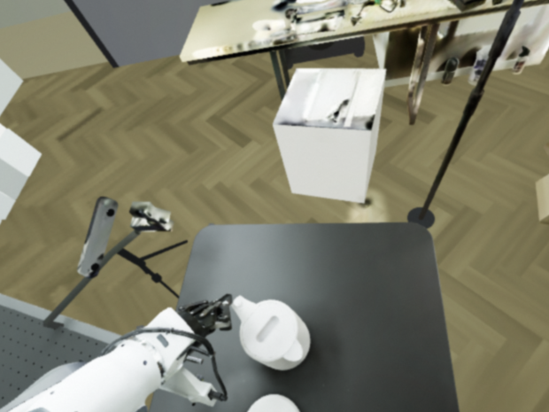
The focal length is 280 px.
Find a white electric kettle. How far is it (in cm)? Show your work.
Location: (284, 341)
Edges: (254, 359), (282, 303)
Apparent span = √((282 − 254)² + (359 − 303)²) = 63 px
True span ≈ 12.1 cm
Distance = focal length × true span / apparent span = 280 × 12.1 / 63 = 53.8 cm
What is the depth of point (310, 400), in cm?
63.4
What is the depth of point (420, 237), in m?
0.757
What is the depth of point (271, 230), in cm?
85.5
